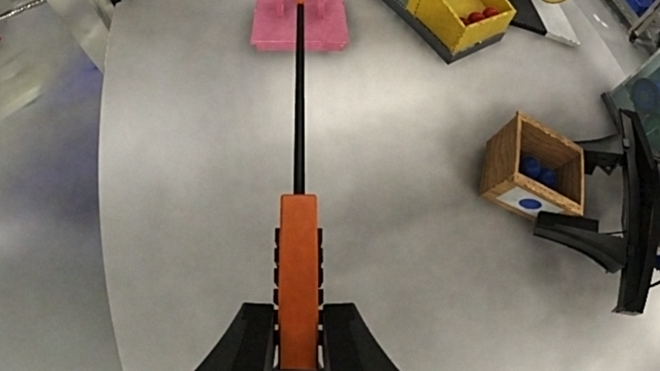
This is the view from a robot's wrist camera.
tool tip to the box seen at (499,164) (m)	0.159
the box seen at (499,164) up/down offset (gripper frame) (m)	0.056 up
